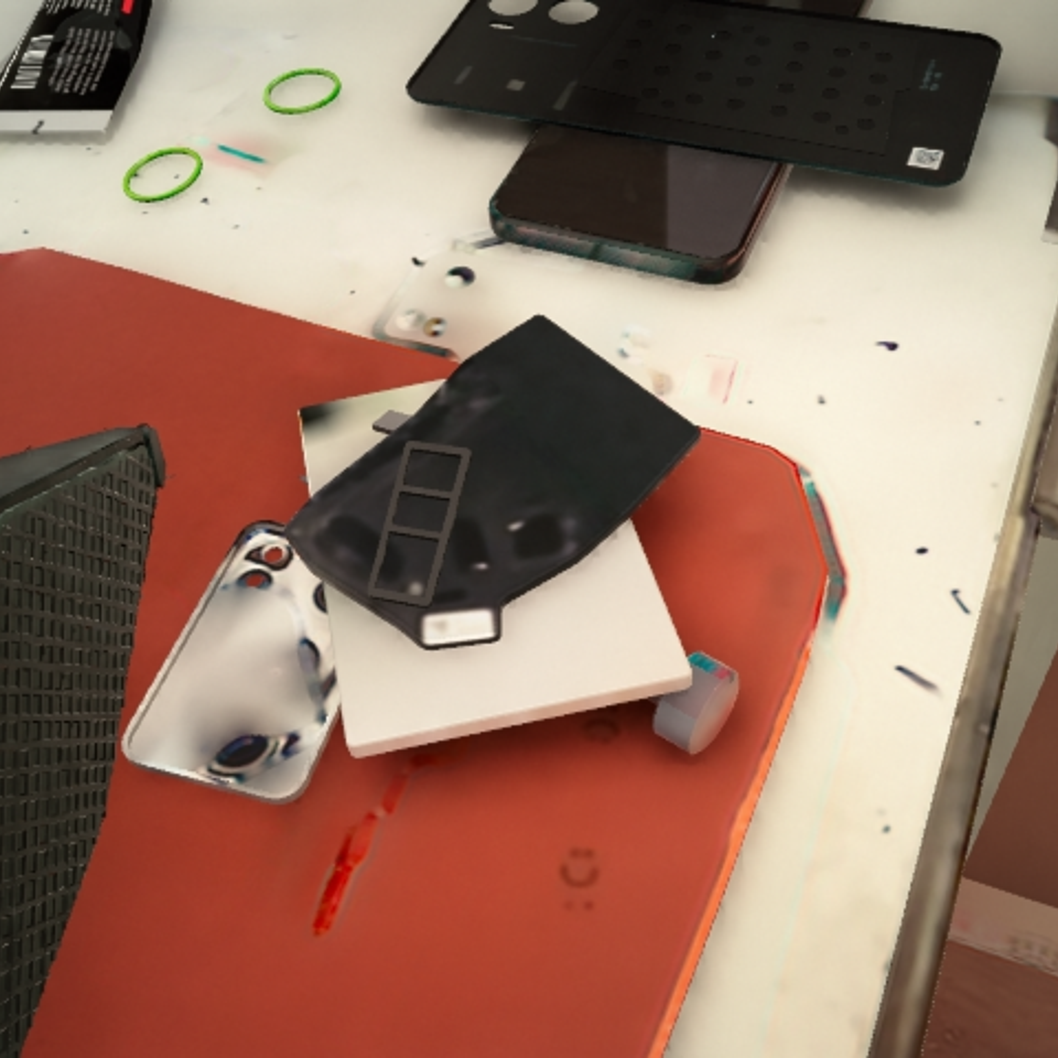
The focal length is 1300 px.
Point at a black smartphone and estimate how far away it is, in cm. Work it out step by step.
Position in the image: (638, 192)
Opposite edges: (500, 183), (762, 227)
Apparent size = sqrt((762 - 500)**2 + (227 - 183)**2) = 266 px
Real size ~ 7.3 cm
Depth = focal length * real size / apparent size = 1300 * 7.3 / 266 = 35.7 cm
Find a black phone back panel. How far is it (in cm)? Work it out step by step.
Position in the image: (854, 89)
Opposite edges: (447, 27), (982, 114)
Apparent size = sqrt((982 - 447)**2 + (114 - 27)**2) = 542 px
Real size ~ 16.4 cm
Depth = focal length * real size / apparent size = 1300 * 16.4 / 542 = 39.3 cm
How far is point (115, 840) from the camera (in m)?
0.247
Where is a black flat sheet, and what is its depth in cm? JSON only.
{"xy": [611, 448], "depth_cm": 26.5}
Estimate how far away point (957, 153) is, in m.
0.349
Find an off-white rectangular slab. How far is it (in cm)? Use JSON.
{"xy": [609, 624], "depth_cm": 24.3}
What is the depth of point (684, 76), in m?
0.380
